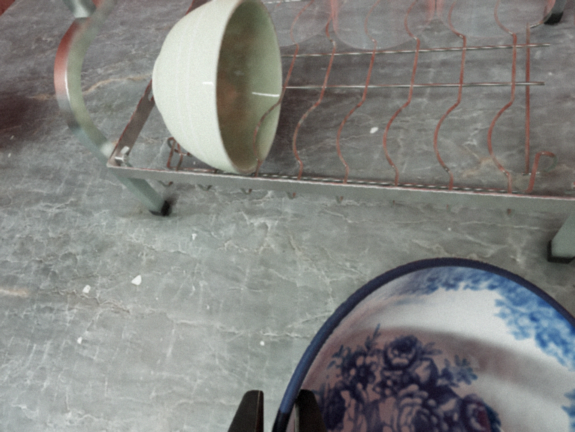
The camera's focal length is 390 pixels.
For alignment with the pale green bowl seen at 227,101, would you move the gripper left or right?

left

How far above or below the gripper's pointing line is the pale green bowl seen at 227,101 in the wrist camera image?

up: 18 mm

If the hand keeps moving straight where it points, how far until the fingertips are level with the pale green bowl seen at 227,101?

261 mm

